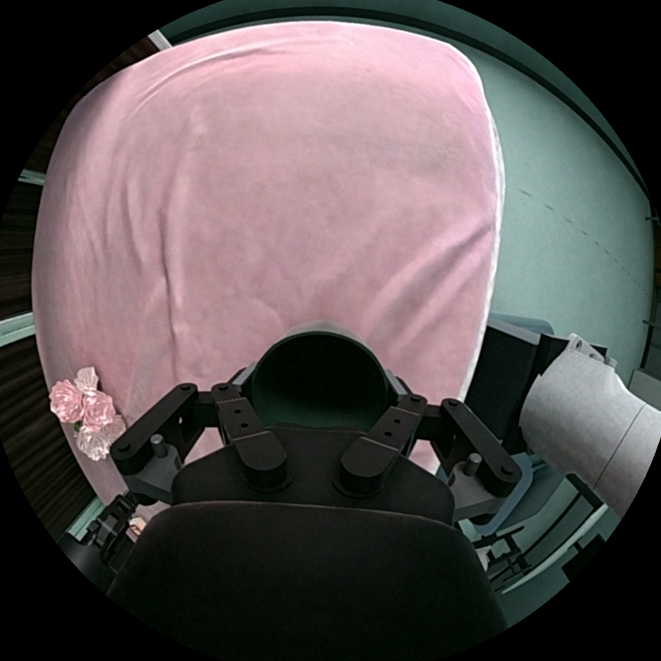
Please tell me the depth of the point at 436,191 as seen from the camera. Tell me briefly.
About 180 mm.
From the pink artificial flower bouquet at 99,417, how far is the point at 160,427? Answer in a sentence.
I'd say 268 mm.
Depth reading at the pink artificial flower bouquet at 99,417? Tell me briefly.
Somewhere near 185 mm.
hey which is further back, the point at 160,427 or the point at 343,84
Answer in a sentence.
It would be the point at 343,84.
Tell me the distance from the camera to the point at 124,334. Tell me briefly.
209 mm.
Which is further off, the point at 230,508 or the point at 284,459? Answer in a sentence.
I think the point at 284,459.
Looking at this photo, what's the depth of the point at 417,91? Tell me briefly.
Maybe 150 mm.
